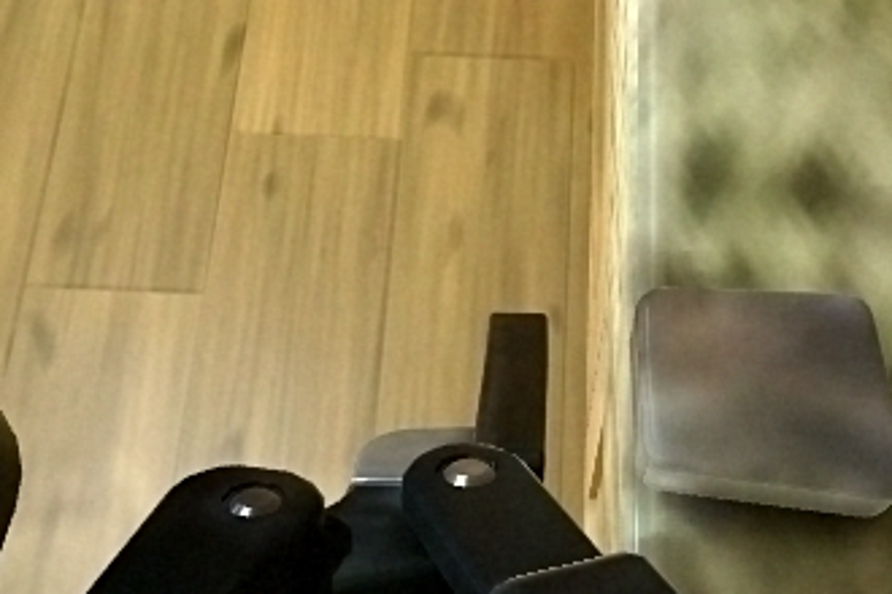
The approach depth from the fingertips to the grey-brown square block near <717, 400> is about 9 millimeters.
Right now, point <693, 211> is 47 millimeters from the gripper tips.
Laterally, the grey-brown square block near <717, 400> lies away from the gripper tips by 7 millimeters to the left.
